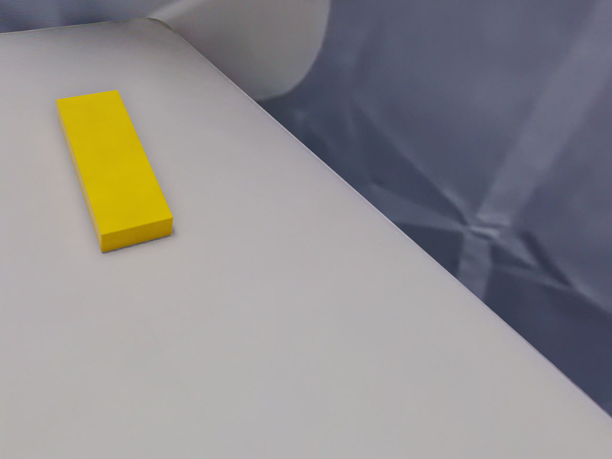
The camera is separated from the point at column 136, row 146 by 25.7 cm.
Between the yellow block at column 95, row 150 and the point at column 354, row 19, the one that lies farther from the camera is the point at column 354, row 19.
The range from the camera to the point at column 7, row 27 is 35.2 cm.
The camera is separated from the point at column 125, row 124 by 26.6 cm.
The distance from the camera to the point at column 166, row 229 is 23.4 cm.
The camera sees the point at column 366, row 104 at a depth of 37.2 cm.
